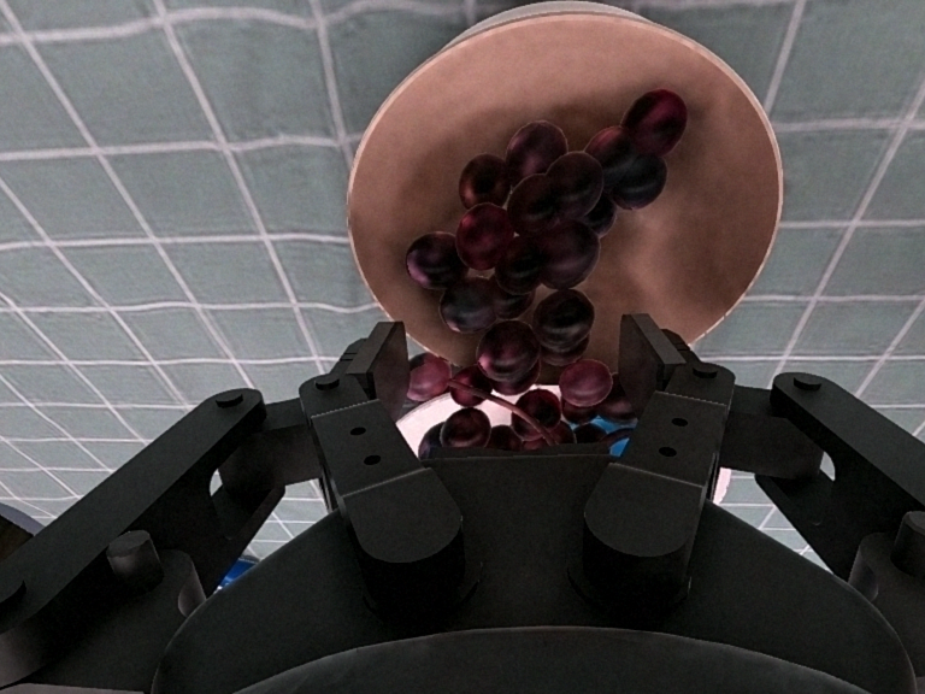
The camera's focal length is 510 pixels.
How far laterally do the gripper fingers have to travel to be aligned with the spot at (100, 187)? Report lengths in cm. 15.9 centimeters to the left.
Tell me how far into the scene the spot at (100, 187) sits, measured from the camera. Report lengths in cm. 19.9 centimeters.
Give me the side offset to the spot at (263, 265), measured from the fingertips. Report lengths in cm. 10.8 centimeters to the left.
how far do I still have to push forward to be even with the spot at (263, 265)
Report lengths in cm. 7.8 centimeters.
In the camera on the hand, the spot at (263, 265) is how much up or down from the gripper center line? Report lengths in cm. 0.5 centimeters up.
